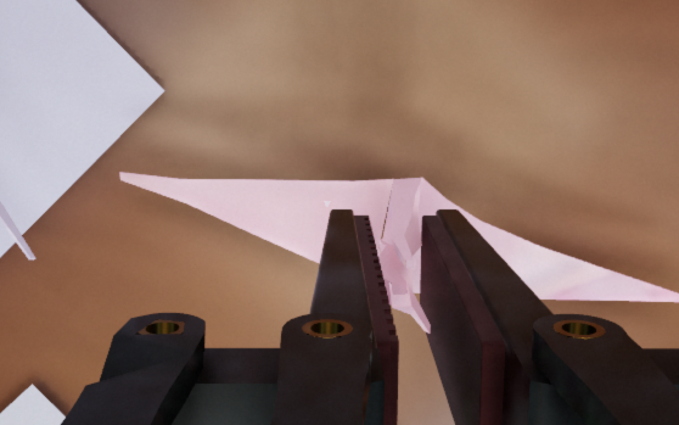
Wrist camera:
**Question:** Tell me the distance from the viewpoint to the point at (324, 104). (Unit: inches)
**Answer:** roughly 9 inches

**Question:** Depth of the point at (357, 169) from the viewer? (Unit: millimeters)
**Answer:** roughly 241 millimeters

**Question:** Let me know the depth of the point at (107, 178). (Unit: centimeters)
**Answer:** roughly 25 centimeters

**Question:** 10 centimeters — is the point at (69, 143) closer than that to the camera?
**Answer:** no

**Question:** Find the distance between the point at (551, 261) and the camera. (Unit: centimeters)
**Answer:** roughly 22 centimeters

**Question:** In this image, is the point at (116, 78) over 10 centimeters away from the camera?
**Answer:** yes

